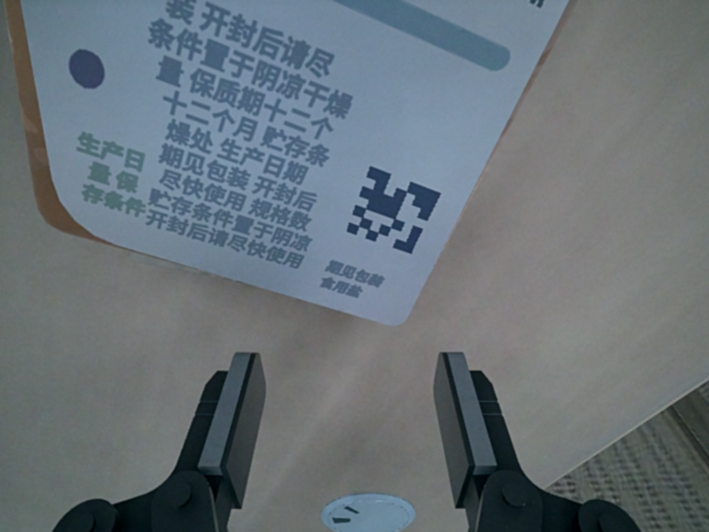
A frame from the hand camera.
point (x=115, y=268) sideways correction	9.7 cm to the left
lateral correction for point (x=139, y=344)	left
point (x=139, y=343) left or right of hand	left
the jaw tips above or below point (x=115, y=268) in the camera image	below
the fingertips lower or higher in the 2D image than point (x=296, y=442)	higher
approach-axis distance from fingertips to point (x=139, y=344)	5.4 cm
